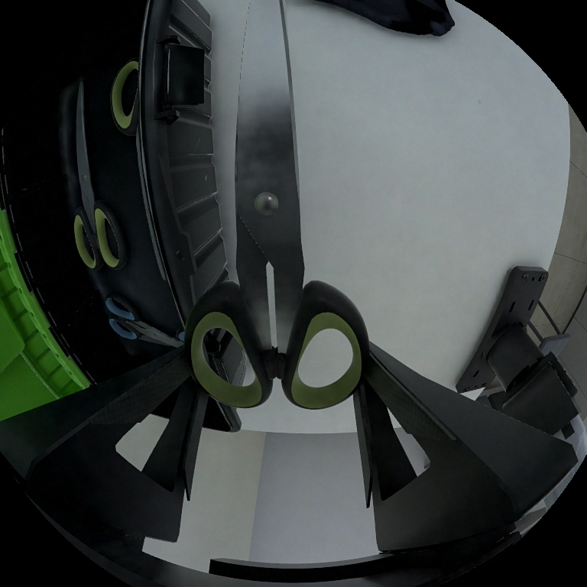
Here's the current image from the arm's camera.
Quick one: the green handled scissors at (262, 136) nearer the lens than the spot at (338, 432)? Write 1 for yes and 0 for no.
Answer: 1
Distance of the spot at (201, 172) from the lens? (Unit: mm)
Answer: That's 120 mm.
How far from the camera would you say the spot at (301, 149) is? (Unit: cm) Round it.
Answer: Looks like 14 cm.
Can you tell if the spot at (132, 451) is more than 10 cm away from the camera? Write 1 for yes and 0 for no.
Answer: 1
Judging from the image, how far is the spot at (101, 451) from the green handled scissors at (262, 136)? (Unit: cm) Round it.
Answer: roughly 7 cm
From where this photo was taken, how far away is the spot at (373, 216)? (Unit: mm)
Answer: The camera is 157 mm from the spot at (373, 216).
